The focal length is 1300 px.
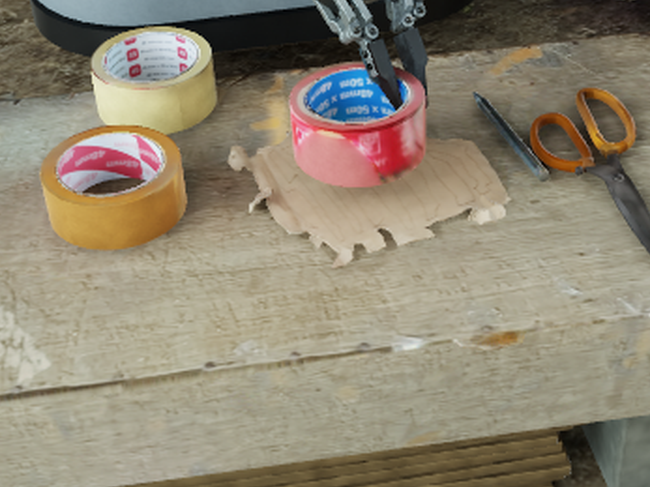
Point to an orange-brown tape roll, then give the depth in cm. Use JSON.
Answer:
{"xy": [90, 152], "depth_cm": 100.4}

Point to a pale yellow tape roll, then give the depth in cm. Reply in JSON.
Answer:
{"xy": [180, 75], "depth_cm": 105.5}

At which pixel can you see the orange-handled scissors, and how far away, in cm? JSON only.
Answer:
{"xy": [641, 225], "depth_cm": 94.3}

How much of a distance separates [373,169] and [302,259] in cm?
8.5

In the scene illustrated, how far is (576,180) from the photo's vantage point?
0.998 meters

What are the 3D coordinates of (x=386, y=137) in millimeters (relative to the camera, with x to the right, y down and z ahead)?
(45, -77, 941)

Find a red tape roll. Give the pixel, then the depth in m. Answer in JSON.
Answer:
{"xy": [369, 133], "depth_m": 0.934}

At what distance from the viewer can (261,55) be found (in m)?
1.684

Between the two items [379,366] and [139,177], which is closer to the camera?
[379,366]

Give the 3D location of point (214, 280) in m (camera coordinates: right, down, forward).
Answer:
(-0.079, 0.026, 0.927)

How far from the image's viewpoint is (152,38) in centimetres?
111.2

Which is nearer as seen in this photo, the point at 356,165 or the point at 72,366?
the point at 72,366

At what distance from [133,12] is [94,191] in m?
0.556

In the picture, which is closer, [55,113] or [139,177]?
[139,177]

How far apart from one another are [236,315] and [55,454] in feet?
0.508

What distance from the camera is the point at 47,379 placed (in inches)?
33.76

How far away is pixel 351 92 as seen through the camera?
3.326 ft

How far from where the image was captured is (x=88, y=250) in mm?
960

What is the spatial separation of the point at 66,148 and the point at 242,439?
265 mm

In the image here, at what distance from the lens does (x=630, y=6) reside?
5.738ft

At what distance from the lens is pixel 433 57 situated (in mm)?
1148
